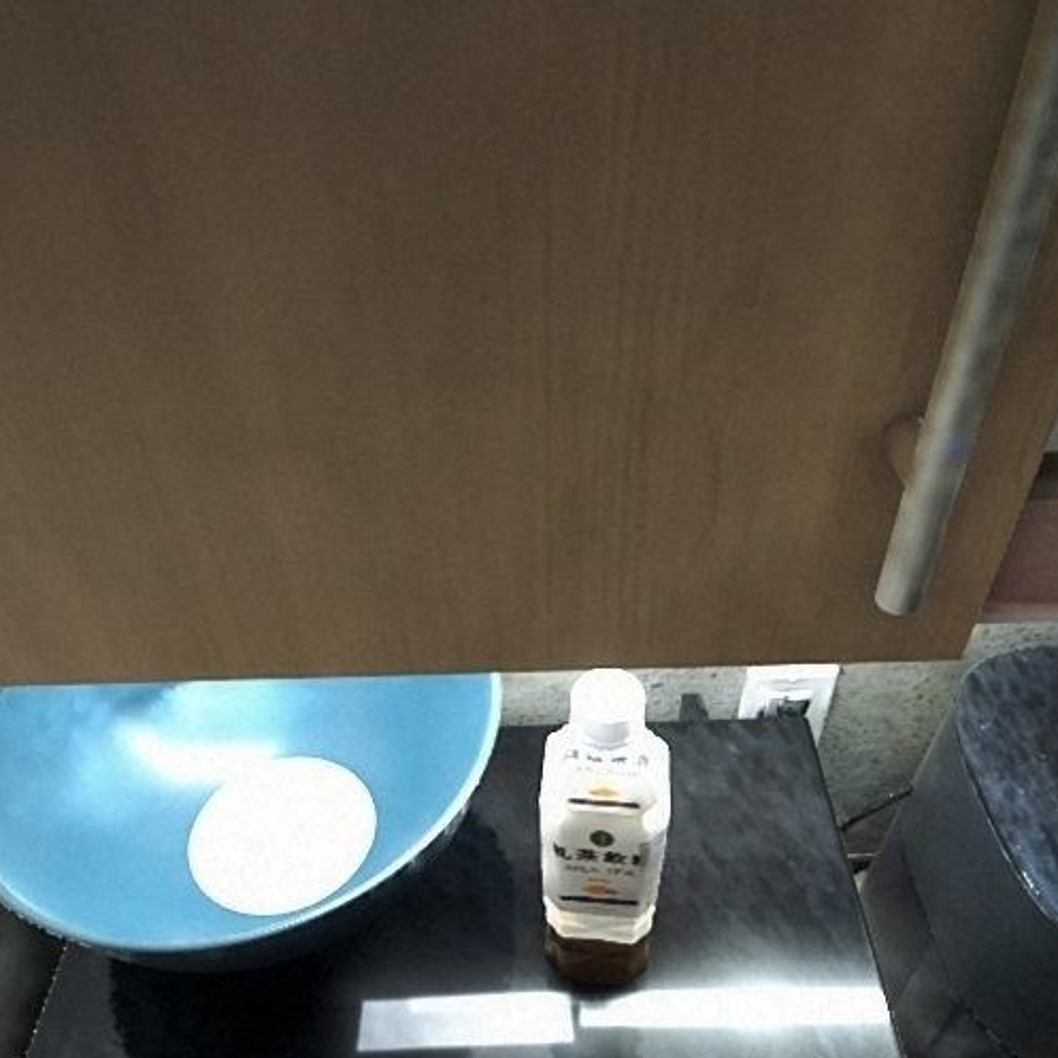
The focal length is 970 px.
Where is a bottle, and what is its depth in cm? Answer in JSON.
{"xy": [609, 939], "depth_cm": 51.2}
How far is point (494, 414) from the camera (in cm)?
24.2
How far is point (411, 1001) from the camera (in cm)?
54.8
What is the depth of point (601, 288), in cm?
21.9
